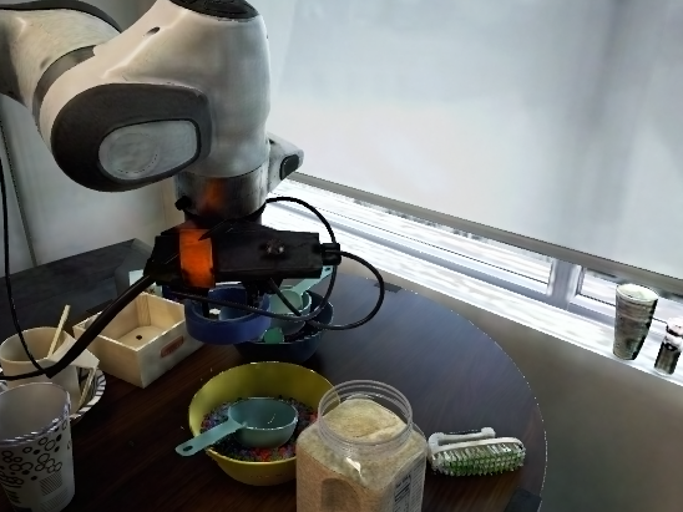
Question: How far back from the lens is the yellow bowl near (279, 383), in mm? Tell me briefly.
Answer: The depth is 717 mm.

Question: Depth estimate for pixel (33, 309), please. Report lengths in mm. Tell me briefly.
Answer: About 1652 mm.

Question: How far away does the patterned paper cup near (45, 490) sit from the point where this was shot, in mm? Tell me briefly.
Answer: Maybe 554 mm.

